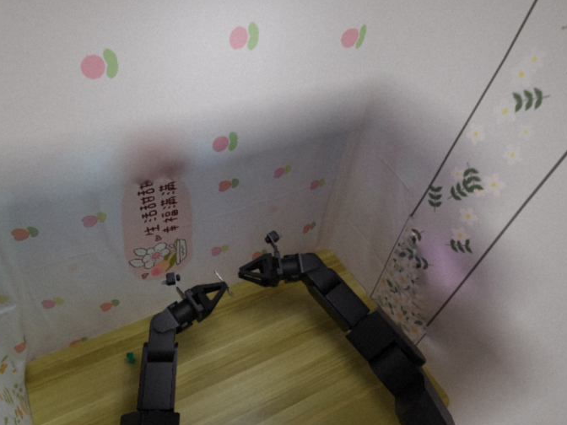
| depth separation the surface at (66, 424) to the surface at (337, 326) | 29.9 cm. |
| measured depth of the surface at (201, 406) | 102.3 cm. |
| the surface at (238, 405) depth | 103.8 cm. |
